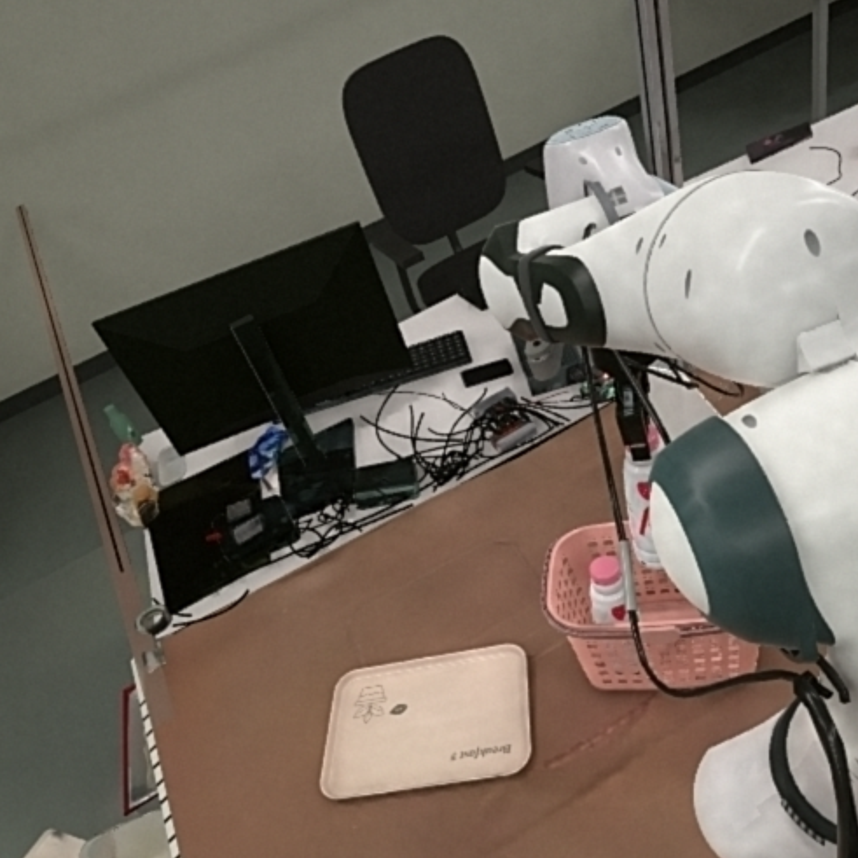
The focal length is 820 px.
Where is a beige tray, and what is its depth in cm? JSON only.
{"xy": [399, 717], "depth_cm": 121.5}
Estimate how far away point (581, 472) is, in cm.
150.5
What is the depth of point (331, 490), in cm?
164.0
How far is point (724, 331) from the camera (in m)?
0.389
